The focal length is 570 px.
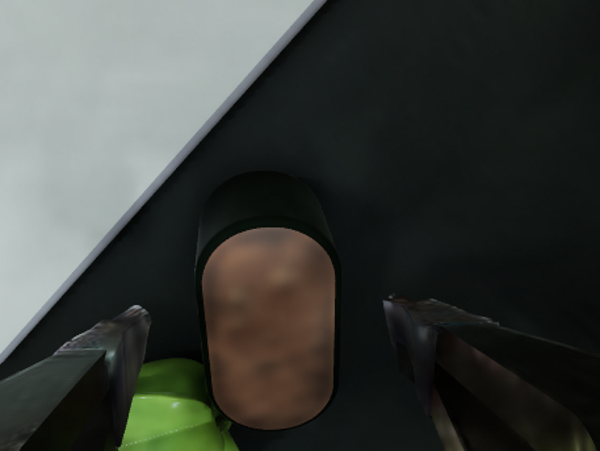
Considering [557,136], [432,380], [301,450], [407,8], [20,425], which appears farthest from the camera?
[301,450]

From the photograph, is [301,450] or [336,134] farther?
[301,450]

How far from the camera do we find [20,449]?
0.234ft

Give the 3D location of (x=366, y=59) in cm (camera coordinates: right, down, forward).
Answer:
(1.7, -4.4, 15.4)

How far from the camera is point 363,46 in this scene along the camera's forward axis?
0.499 ft

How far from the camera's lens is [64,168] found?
5.89 inches

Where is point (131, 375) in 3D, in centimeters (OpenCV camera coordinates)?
(-4.1, 3.6, 13.4)

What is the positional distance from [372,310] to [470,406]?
0.068m

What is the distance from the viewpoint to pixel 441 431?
127 millimetres

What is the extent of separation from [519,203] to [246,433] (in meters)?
0.122

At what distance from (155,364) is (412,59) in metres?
0.122

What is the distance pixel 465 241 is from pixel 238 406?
0.085 m

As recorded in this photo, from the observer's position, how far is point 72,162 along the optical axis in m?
0.149

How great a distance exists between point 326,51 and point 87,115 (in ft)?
0.213

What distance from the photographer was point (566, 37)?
6.22 inches

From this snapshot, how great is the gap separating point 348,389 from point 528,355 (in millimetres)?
112

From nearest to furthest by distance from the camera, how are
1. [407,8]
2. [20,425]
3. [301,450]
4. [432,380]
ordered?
[20,425] → [432,380] → [407,8] → [301,450]

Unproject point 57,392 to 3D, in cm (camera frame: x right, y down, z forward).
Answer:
(-4.1, 2.8, 9.2)

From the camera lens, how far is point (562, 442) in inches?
3.21

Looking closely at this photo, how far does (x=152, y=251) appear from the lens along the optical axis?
17.2 centimetres

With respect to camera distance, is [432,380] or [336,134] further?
[336,134]

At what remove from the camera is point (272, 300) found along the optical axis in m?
0.144

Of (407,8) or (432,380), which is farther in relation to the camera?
(407,8)
